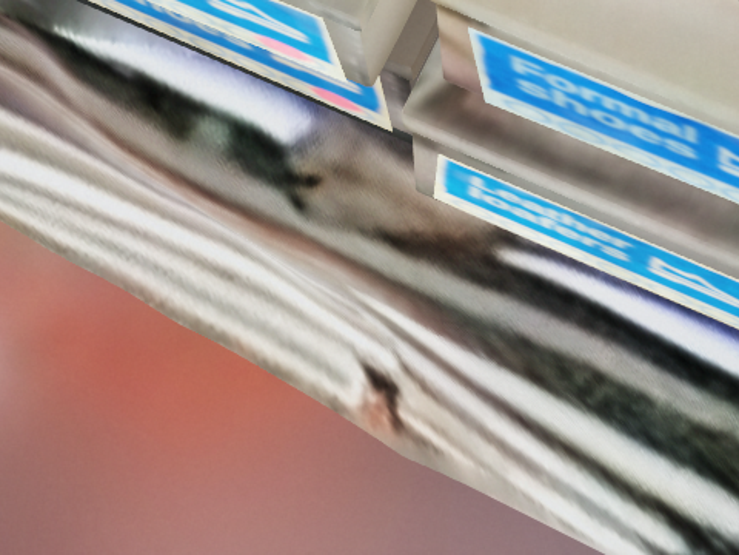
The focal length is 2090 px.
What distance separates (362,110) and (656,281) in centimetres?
13.1

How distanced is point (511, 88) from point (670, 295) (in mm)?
139

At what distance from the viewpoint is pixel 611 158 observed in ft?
2.355

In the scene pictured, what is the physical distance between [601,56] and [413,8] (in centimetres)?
14.2

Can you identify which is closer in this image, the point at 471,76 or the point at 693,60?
the point at 693,60

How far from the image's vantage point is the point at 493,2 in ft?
2.035

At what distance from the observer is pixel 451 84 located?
729 mm

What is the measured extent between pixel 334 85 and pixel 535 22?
0.183 metres

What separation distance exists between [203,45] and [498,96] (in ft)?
0.575

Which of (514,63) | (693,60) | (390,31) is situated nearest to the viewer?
(693,60)

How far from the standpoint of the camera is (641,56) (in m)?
0.612

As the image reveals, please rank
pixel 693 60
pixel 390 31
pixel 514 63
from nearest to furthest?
pixel 693 60, pixel 514 63, pixel 390 31

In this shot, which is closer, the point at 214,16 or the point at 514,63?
the point at 514,63

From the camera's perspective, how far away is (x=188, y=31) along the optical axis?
2.657ft

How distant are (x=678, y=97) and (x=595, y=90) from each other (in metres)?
0.032

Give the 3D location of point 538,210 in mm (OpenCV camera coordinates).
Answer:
(61, -24, 753)

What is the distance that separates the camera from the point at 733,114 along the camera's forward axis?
23.97 inches

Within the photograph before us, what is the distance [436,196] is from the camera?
792mm

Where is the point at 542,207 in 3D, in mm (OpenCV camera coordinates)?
(62, -25, 748)

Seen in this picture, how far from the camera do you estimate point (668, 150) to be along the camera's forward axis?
656 millimetres

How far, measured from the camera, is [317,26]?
68.3cm

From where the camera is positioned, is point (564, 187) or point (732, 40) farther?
point (564, 187)

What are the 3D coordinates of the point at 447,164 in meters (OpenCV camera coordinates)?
(0.028, -0.041, 0.752)
